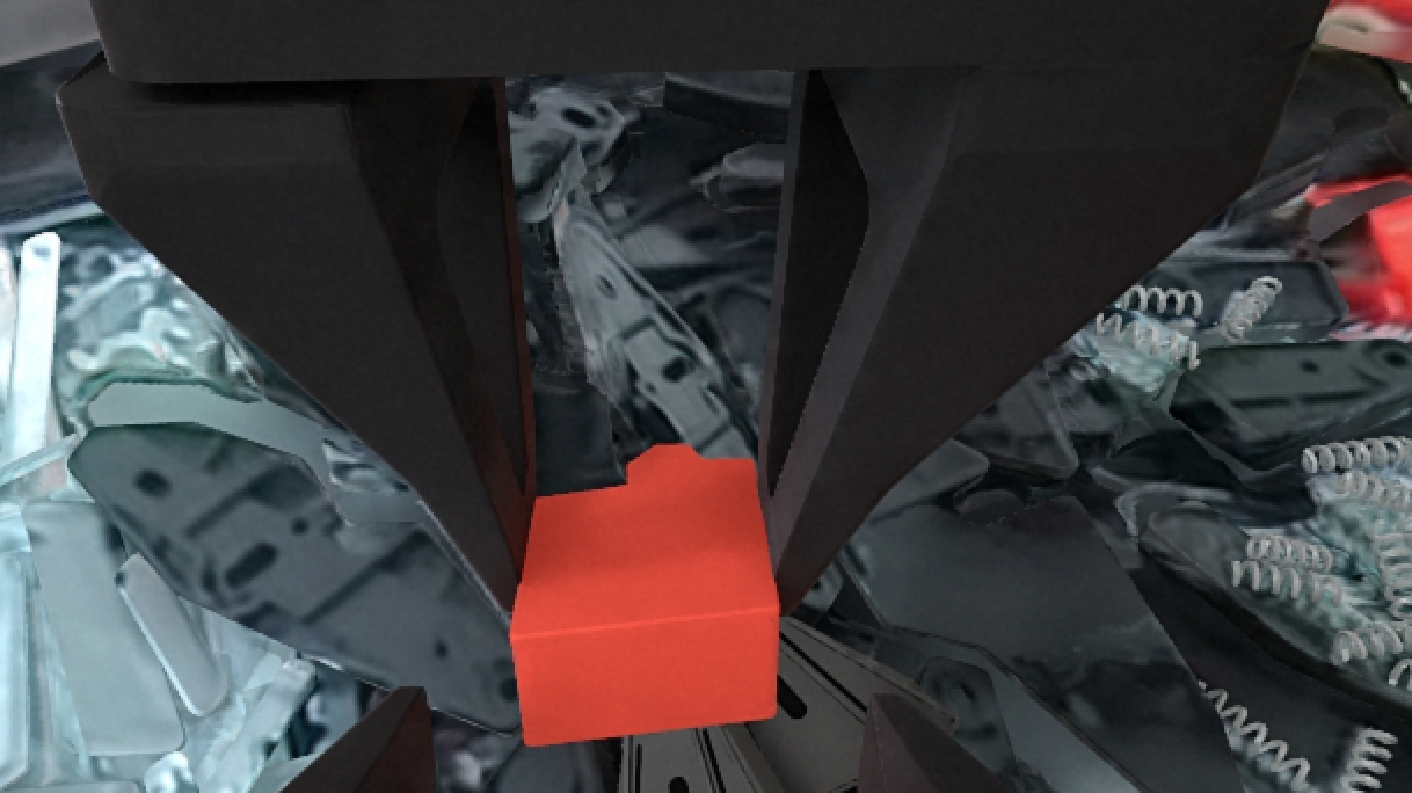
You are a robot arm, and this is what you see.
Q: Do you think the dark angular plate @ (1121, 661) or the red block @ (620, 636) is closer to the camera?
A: red block
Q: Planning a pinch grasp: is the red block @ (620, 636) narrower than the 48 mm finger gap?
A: yes
